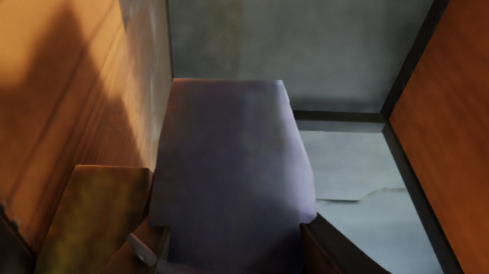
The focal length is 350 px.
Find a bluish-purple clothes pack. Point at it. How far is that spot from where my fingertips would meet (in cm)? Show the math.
Where the fingertips would meet: pixel (229, 217), depth ≈ 9.5 cm
Bluish-purple clothes pack: pixel (238, 253), depth ≈ 7.2 cm
Ahead = object depth − fingertip depth = 7.2 − 9.5 = -2.3 cm
Right of the fingertips ≈ 0.0 cm
Down from the fingertips ≈ 0.3 cm
Total distance = √(ahead² + right² + down²) = √((-2.3)² + 0.0² + 0.3²) = 2.3 cm
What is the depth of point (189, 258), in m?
0.07
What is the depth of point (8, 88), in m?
0.09
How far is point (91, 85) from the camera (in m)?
0.15
